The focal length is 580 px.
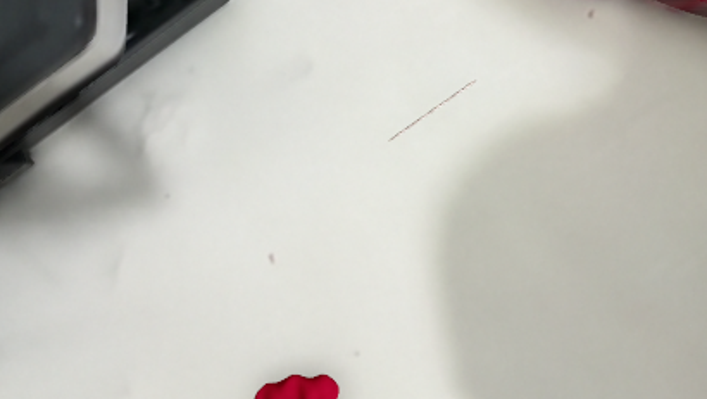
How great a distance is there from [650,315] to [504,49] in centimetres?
10.0

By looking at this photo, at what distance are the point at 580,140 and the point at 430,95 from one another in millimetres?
52

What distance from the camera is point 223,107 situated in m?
0.196

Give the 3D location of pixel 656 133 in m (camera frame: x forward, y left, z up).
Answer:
(0.194, -0.100, 0.022)

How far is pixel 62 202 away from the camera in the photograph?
19.6cm

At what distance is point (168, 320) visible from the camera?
0.194 meters

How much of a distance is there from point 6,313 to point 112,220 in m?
0.047

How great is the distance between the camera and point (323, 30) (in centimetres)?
19.7

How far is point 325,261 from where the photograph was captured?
194 millimetres

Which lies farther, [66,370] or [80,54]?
[66,370]

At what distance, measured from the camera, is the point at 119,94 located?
19.7 centimetres

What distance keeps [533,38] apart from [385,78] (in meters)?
0.052

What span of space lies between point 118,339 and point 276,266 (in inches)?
2.28

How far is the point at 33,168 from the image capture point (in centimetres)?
19.7

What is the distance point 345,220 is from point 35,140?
0.106 metres

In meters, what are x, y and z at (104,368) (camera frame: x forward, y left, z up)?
(0.194, 0.083, -0.056)

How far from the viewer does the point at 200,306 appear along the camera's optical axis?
0.638 feet

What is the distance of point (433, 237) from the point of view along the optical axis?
19.4 centimetres

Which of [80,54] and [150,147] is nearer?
[80,54]

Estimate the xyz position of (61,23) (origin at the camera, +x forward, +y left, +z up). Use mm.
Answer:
(114, 58, 35)
